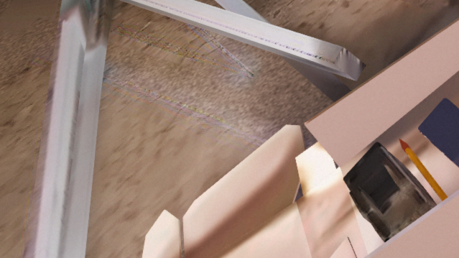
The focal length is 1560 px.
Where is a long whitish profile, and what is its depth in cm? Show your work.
Location: (63, 149)
Endpoints: (35, 177), (91, 184)
Span in the image = sqrt((91 - 35)^2 + (184 - 177)^2) = 56 px
Physical span: about 7.7 cm
Distance from the camera = focal length * physical span / span in the image = 1560 * 7.7 / 56 = 214.5 cm
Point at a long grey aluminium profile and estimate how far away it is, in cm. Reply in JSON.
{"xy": [332, 57], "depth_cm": 177.8}
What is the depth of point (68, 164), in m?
2.14
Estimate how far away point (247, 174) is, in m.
1.86
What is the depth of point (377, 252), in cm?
153.0
